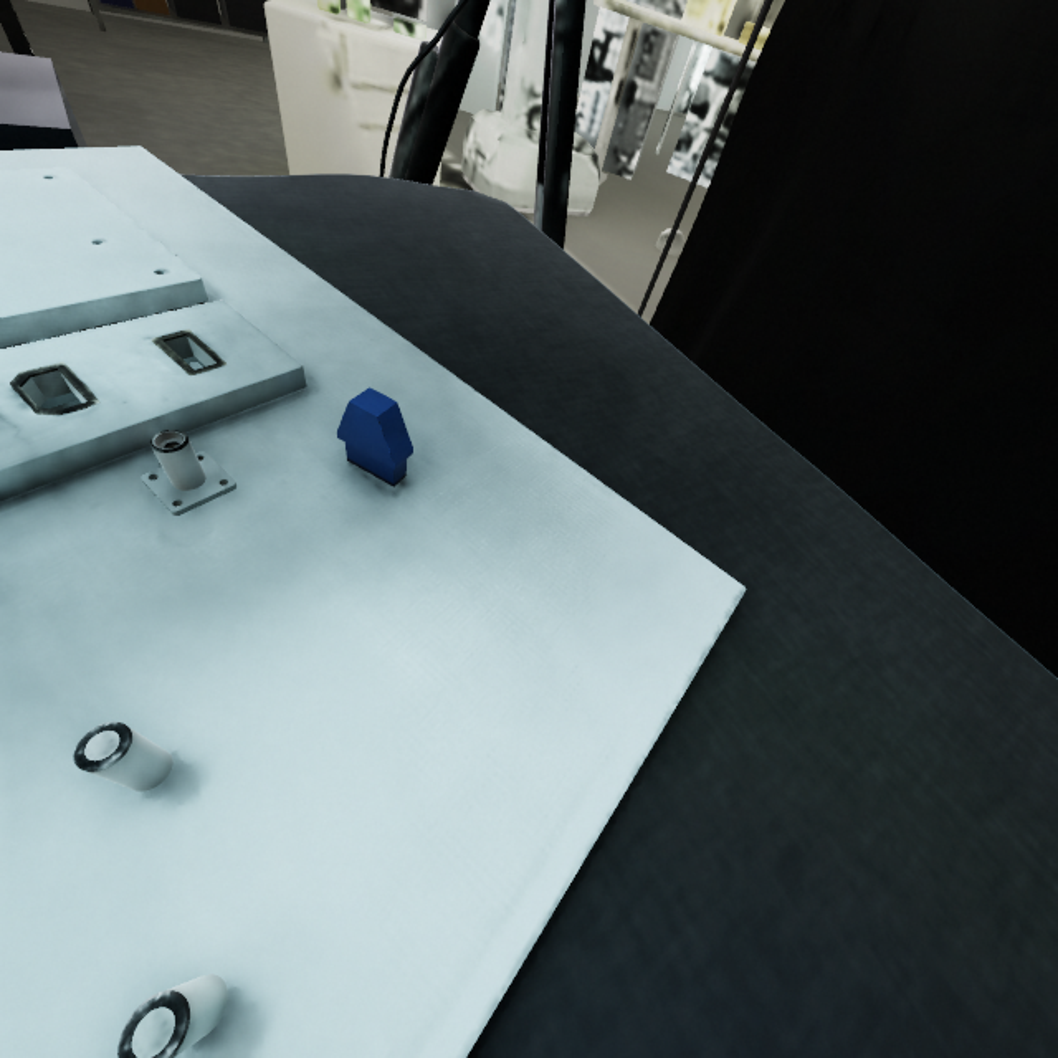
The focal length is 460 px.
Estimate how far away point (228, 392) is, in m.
0.146
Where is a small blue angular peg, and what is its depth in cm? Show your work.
Position in the image: (372, 410)
Opposite edges: (343, 415), (412, 454)
Apparent size = sqrt((412 - 343)**2 + (454 - 415)**2) = 79 px
Actual size ~ 2.2 cm
Depth = focal length * actual size / apparent size = 460 * 2.2 / 79 = 12.8 cm
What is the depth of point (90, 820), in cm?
8.5
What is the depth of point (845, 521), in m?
0.194
